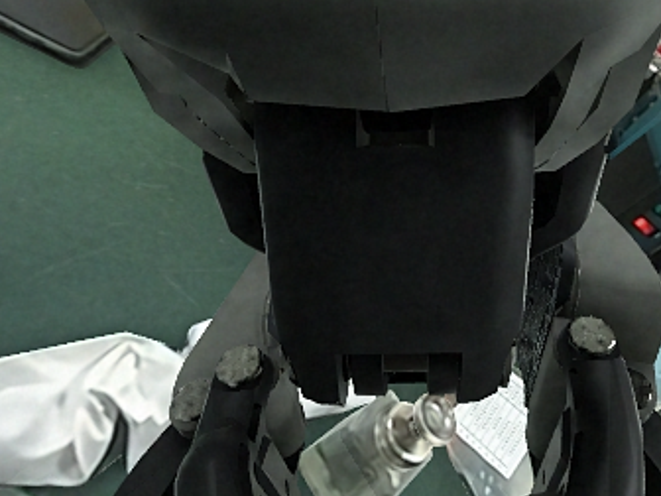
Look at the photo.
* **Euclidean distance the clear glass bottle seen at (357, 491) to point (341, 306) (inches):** 10.6
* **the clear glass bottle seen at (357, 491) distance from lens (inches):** 10.9
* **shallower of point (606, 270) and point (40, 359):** point (606, 270)
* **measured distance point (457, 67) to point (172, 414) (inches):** 3.4
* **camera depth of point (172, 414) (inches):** 3.7
